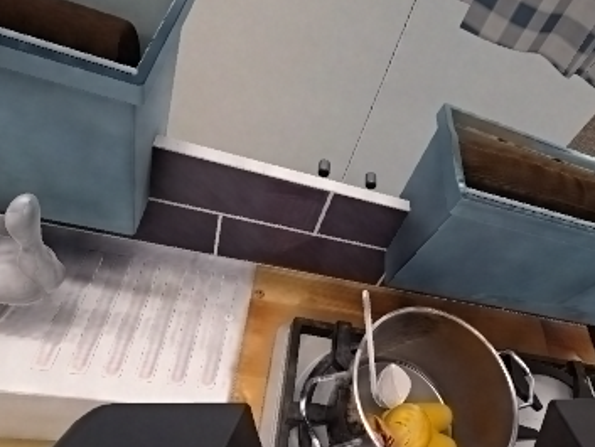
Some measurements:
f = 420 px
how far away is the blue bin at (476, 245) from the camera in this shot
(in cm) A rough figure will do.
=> 23
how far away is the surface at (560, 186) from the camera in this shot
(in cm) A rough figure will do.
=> 25
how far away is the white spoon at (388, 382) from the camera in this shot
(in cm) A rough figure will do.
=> 26
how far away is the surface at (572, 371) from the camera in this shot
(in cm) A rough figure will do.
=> 30
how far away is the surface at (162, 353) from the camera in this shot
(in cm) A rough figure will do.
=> 29
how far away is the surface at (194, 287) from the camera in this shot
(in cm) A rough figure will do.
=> 32
